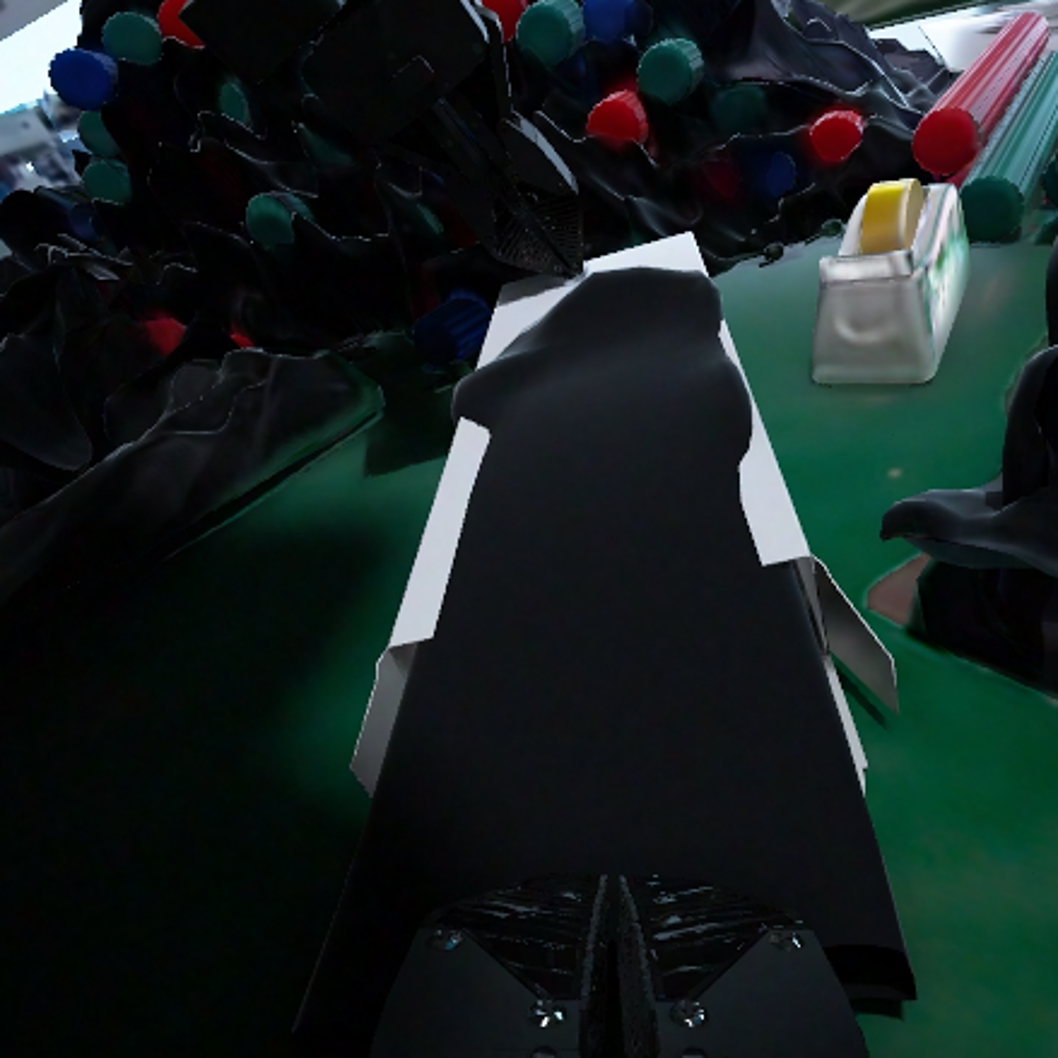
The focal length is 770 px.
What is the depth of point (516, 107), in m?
0.528
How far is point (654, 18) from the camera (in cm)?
49.2
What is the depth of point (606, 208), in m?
0.503
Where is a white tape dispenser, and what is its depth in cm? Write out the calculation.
Pixel: (917, 230)
Edge pixels: (883, 385), (904, 178)
Size in pixels = √((904 - 883)² + (385 - 178)²) = 208 px
Real size ≈ 9.9 cm
Depth = focal length · real size / size in pixels = 770 · 9.9 / 208 = 36.6 cm
